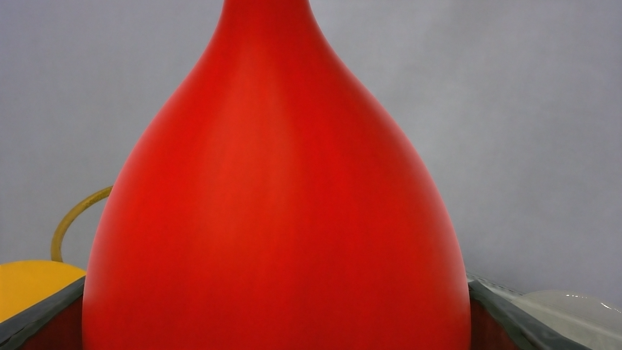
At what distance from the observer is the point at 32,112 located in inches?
17.13

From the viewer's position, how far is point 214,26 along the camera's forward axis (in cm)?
59.0

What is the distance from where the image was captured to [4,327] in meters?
0.108

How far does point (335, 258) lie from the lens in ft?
0.302

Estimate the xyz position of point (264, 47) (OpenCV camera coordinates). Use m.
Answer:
(-0.006, -0.017, 0.089)

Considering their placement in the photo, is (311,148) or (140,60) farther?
(140,60)

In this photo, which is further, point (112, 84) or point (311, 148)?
point (112, 84)

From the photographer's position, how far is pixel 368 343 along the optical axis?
0.096 m

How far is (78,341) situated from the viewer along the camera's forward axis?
127 mm

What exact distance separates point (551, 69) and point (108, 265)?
0.560 m

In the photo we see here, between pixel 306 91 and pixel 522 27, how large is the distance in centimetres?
54.1

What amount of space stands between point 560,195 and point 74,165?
0.466 m

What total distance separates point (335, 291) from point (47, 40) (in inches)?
15.43

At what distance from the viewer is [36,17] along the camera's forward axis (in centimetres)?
41.2

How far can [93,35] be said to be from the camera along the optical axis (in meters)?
0.461

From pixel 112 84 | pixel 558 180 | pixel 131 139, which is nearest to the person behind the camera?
pixel 112 84

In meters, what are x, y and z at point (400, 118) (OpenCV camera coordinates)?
(0.096, -0.060, 0.694)
